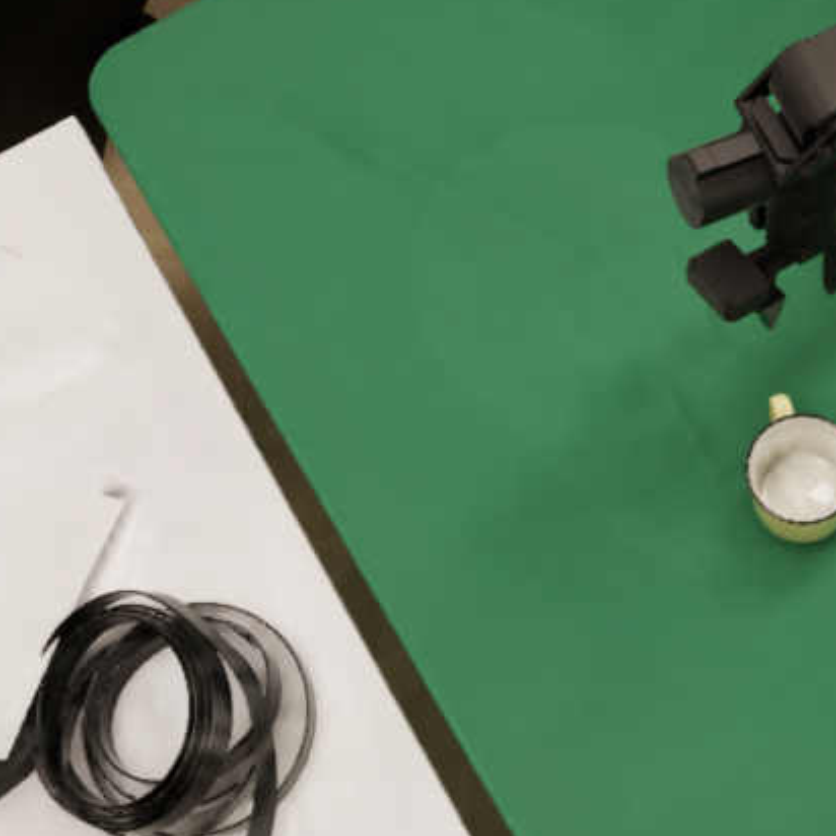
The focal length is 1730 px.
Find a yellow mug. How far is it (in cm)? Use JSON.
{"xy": [800, 496], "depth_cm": 150.6}
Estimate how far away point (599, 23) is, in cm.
170.6
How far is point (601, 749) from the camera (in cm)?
145.1
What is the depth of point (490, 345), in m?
1.589
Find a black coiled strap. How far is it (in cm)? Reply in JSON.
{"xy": [183, 794], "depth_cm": 140.2}
